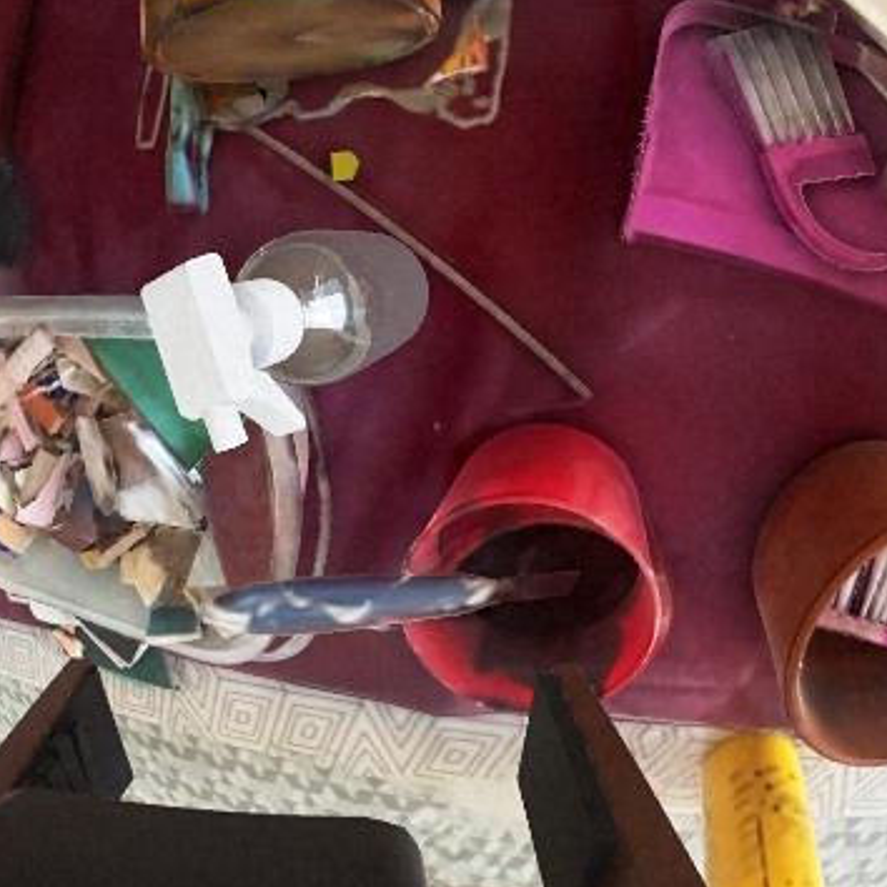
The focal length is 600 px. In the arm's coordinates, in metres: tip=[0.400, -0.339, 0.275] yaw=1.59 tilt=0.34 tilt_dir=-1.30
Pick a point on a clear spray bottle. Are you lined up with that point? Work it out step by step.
Clear spray bottle: pixel (354, 326)
Spot straight below the gripper: (496, 411)
Offset right in the picture ≈ -0.037 m
Offset up in the picture ≈ 0.049 m
Picture right, in the arm's axes = (cos(yaw), sin(yaw)) = (cos(1.59), sin(1.59)) = (-0.019, 1.000)
Picture up, in the arm's axes = (-sin(yaw), cos(yaw)) = (-1.000, -0.019)
Move = offset right × picture right + offset up × picture up = -0.037 × (-0.019, 1.000) + 0.049 × (-1.000, -0.019) = (-0.048, -0.038) m
Goal = tip + move = (0.400, -0.339) + (-0.048, -0.038) = (0.352, -0.377) m
Distance to move = √((-0.048)² + (-0.038)²) = 0.061 m
Lined up (within 0.02 m)? 0.061 ≥ 0.02, so no
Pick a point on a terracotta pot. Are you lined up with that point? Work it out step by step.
Terracotta pot: pixel (825, 524)
Spot straight below the gripper: (496, 411)
Offset right in the picture ≈ 0.143 m
Offset up in the picture ≈ -0.008 m
Picture right, in the arm's axes = (cos(yaw), sin(yaw)) = (cos(1.59), sin(1.59)) = (-0.019, 1.000)
Picture up, in the arm's axes = (-sin(yaw), cos(yaw)) = (-1.000, -0.019)
Move = offset right × picture right + offset up × picture up = 0.143 × (-0.019, 1.000) + (-0.008) × (-1.000, -0.019) = (0.005, 0.143) m
Goal = tip + move = (0.400, -0.339) + (0.005, 0.143) = (0.405, -0.196) m
Distance to move = √(0.005² + 0.143²) = 0.143 m
Lined up (within 0.02 m)? 0.143 ≥ 0.02, so no
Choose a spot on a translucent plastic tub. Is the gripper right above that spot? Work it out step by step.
Translucent plastic tub: pixel (119, 600)
Spot straight below the gripper: (496, 411)
Offset right in the picture ≈ -0.211 m
Offset up in the picture ≈ -0.122 m
Picture right, in the arm's axes = (cos(yaw), sin(yaw)) = (cos(1.59), sin(1.59)) = (-0.019, 1.000)
Picture up, in the arm's axes = (-sin(yaw), cos(yaw)) = (-1.000, -0.019)
Move = offset right × picture right + offset up × picture up = -0.211 × (-0.019, 1.000) + (-0.122) × (-1.000, -0.019) = (0.126, -0.209) m
Goal = tip + move = (0.400, -0.339) + (0.126, -0.209) = (0.526, -0.548) m
Distance to move = √(0.126² + (-0.209)²) = 0.244 m
Lined up (within 0.02 m)? 0.244 ≥ 0.02, so no
